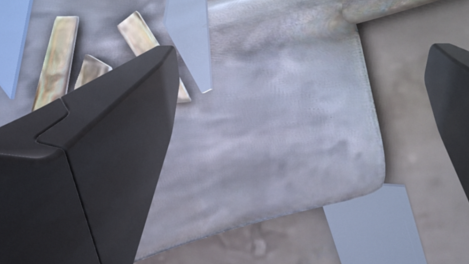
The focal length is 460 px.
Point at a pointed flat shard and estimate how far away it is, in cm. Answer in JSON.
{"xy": [179, 20], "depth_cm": 24.7}
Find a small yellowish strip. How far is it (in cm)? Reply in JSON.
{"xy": [60, 49], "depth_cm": 25.2}
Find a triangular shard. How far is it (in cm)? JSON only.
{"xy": [0, 25], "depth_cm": 25.3}
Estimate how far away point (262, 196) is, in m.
0.249
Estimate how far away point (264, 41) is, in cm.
25.7
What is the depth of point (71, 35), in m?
0.252
